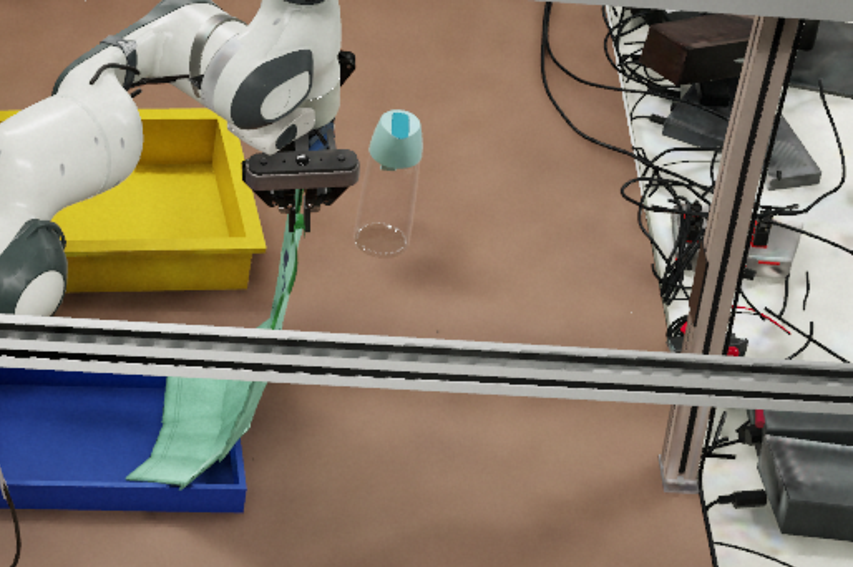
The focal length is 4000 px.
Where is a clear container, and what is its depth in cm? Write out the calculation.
Position in the image: (382, 206)
Opposite edges: (358, 203), (414, 212)
Size in the image = √((414 - 358)² + (212 - 203)²) = 57 px
True size ≈ 7.2 cm
Depth = focal length · true size / size in the image = 4000 · 7.2 / 57 = 505.3 cm
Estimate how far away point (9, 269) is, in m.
3.949
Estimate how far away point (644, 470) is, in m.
4.899
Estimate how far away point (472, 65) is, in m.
5.498
